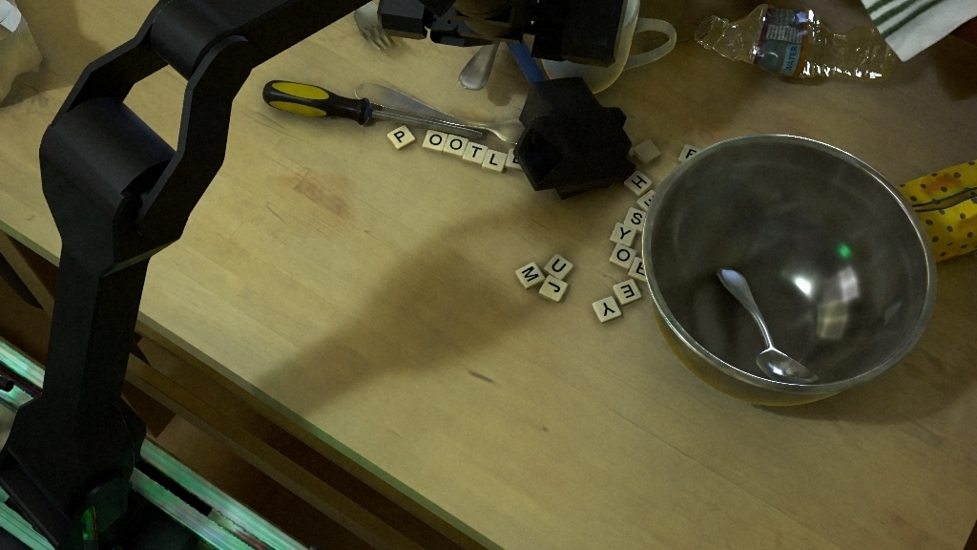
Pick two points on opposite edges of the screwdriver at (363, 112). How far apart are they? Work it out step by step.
Real span ~ 19.3 cm
Edge pixels: (263, 90), (475, 137)
Span in the image = sqrt((475 - 263)**2 + (137 - 90)**2) = 217 px
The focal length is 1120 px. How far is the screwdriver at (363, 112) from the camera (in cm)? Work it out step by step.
Depth = focal length * real span / span in the image = 1120 * 19.3 / 217 = 99.6 cm
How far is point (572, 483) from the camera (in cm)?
86.3
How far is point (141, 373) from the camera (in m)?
1.56
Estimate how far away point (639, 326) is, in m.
0.93
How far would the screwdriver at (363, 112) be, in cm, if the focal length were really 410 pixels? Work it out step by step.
Depth = focal length * real span / span in the image = 410 * 19.3 / 217 = 36.5 cm
